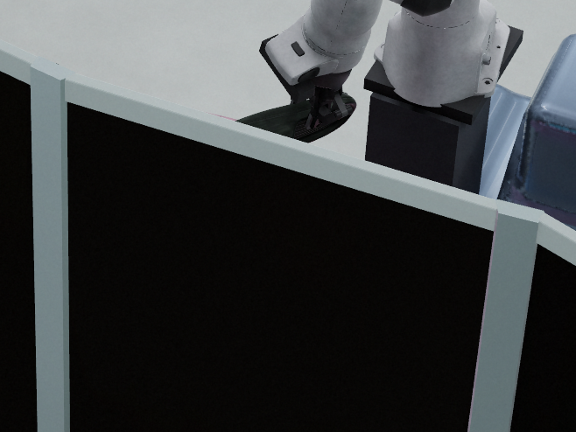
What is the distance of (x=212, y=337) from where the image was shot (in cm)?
328.9

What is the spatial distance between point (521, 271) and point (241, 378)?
406 millimetres

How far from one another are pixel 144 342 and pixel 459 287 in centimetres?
39.9

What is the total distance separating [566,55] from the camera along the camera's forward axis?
15.043 ft

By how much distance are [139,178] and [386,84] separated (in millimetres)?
1416

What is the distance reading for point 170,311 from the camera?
328.4 centimetres

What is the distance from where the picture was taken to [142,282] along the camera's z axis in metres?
3.269

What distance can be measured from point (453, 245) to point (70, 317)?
1.625ft

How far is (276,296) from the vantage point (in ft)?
10.543

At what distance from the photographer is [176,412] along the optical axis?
133.61 inches

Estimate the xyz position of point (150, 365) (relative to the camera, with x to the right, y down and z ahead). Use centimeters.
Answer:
(-14.8, 16.1, 335.7)

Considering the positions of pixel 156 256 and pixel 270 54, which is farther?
pixel 270 54

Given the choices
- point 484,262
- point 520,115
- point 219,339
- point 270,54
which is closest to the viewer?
point 484,262

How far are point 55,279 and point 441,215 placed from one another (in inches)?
18.97

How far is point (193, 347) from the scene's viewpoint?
3310mm

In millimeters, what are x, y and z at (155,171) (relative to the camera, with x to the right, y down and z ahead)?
(-133, -44, 3145)

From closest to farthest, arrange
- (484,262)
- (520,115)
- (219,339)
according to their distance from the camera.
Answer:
(484,262)
(219,339)
(520,115)

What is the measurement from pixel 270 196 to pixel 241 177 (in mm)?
34

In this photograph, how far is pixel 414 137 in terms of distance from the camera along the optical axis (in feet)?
14.989

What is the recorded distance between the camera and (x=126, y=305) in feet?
10.841

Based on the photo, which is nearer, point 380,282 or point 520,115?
point 380,282

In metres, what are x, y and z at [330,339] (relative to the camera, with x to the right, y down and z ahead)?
(0.044, 0.128, 3.232)
